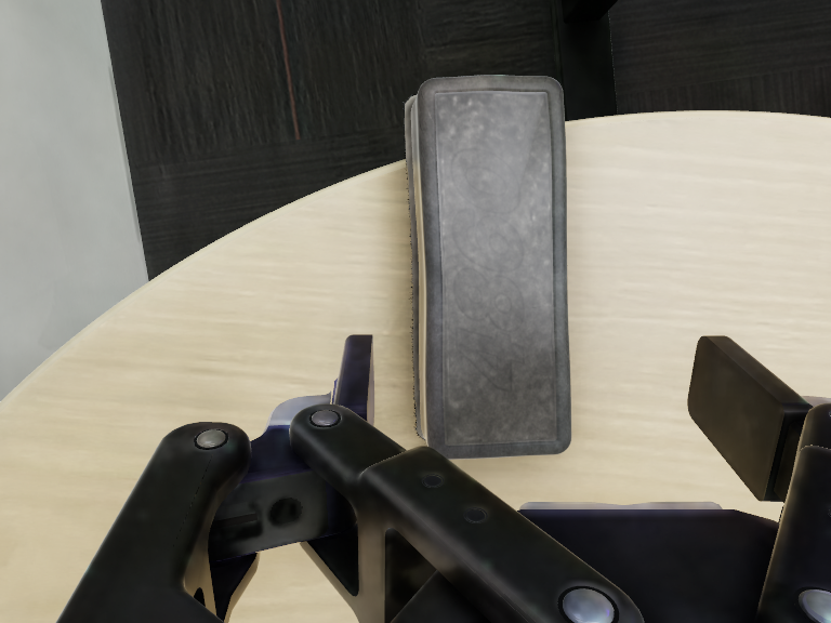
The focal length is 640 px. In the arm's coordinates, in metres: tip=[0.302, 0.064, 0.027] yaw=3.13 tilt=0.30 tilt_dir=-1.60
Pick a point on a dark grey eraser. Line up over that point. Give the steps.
Dark grey eraser: pixel (497, 219)
Where the gripper would land: (501, 334)
Offset right in the picture ≈ -0.002 m
Offset up in the picture ≈ 0.037 m
Picture right, in the arm's axes = (cos(yaw), sin(yaw)) = (cos(3.13), sin(3.13)) = (-1.000, 0.012)
Picture up, in the arm's axes = (-sin(yaw), cos(yaw)) = (-0.012, -1.000)
Move = offset right × picture right + offset up × picture up = -0.002 × (-1.000, 0.012) + 0.037 × (-0.012, -1.000) = (0.002, -0.037) m
Target = tip + move = (0.302, 0.064) + (0.002, -0.037) = (0.304, 0.027) m
Distance to move = √(0.002² + (-0.037)²) = 0.037 m
Lined up already (within 0.02 m)? 0.037 ≥ 0.02, so no
